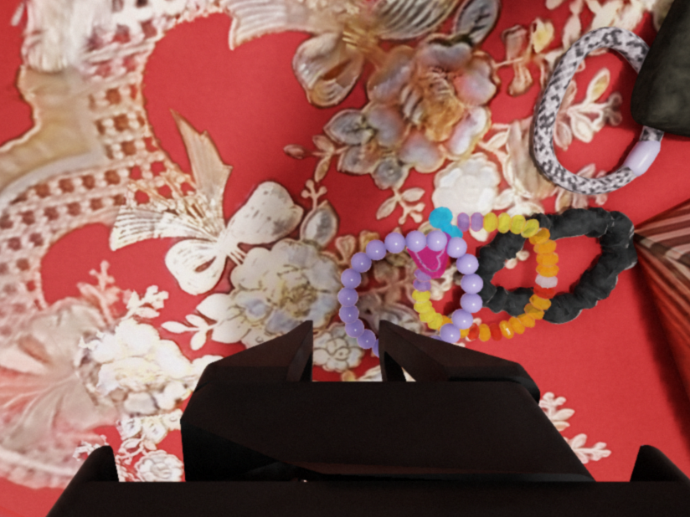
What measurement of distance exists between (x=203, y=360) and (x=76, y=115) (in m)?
0.130

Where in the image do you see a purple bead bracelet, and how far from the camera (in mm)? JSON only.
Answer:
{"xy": [435, 244], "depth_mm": 171}

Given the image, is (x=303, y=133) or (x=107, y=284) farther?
(x=107, y=284)

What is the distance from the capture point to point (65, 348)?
192 millimetres

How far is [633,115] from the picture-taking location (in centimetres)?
15.0

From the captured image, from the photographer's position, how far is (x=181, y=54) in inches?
5.75

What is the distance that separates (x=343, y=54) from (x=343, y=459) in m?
0.144

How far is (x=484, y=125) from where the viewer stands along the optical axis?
16.4cm

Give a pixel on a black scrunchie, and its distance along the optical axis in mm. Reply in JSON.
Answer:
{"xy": [614, 226], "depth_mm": 172}

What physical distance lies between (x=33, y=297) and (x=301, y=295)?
0.133 metres

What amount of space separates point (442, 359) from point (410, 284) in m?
0.098

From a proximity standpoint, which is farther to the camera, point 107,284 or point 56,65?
point 107,284

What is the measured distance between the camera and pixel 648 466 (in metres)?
0.068

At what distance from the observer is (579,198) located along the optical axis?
0.585 ft

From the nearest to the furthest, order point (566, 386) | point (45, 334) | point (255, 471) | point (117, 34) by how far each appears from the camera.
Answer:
point (255, 471) < point (117, 34) < point (45, 334) < point (566, 386)

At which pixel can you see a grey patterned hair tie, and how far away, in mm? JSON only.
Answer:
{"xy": [620, 40], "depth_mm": 148}

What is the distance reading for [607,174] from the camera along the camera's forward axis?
17.5cm

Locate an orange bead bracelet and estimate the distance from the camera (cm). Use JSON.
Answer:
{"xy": [543, 289], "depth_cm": 17.7}

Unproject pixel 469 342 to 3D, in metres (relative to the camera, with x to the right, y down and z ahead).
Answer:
(0.064, 0.043, 0.204)

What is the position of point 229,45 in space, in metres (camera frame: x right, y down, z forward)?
(-0.047, -0.087, 0.146)

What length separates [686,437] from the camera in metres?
0.235
